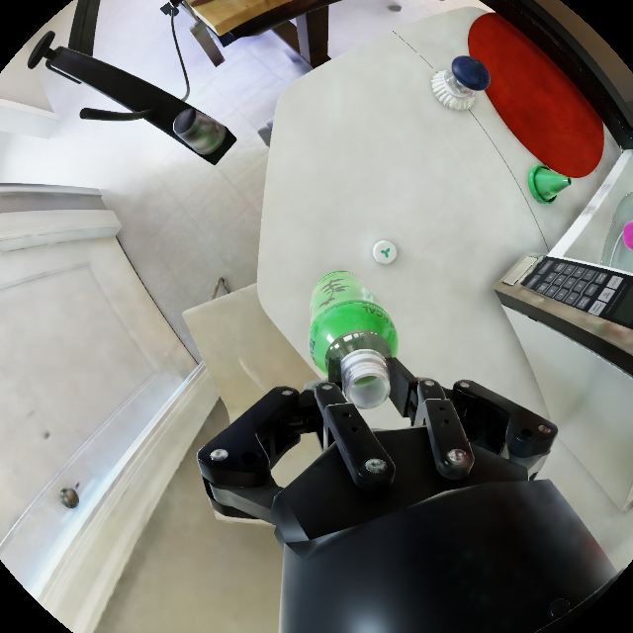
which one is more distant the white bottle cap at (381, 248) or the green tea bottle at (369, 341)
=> white bottle cap
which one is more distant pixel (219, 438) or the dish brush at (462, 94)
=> dish brush at (462, 94)
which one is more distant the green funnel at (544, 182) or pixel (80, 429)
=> pixel (80, 429)
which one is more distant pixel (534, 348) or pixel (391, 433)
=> pixel (534, 348)
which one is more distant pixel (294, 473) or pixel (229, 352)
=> pixel (229, 352)
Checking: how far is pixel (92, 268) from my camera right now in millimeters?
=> 831
